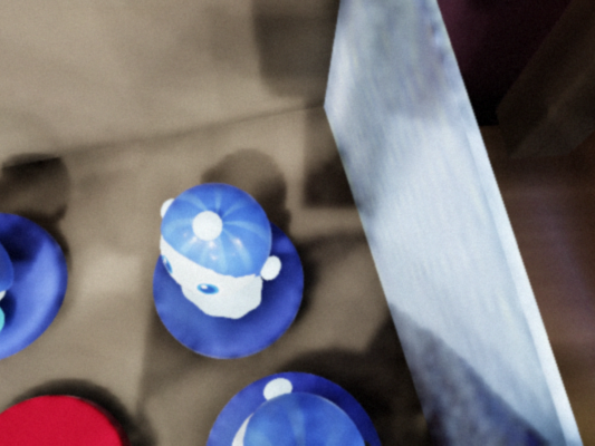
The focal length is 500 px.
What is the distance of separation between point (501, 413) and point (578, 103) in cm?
9.1

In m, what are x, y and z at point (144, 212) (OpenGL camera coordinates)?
(-0.050, 0.003, -0.162)

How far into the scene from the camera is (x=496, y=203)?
8.2 centimetres

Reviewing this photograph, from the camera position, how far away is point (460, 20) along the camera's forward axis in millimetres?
185

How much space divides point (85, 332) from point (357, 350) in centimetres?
8.1

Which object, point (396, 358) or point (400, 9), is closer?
point (400, 9)

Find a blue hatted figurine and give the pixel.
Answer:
[249,269]

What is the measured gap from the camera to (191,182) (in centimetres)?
16.6

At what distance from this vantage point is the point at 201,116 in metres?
0.167

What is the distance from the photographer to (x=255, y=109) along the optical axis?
17.1 cm

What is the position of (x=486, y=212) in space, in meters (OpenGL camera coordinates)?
(0.031, 0.002, -0.083)

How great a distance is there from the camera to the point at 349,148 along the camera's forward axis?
0.517ft

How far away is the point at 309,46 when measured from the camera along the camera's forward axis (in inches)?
5.84

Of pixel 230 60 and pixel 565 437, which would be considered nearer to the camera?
pixel 565 437

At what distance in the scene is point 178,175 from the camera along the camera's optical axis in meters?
0.167

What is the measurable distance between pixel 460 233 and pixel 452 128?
0.065ft

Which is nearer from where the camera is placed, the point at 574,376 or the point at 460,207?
the point at 460,207
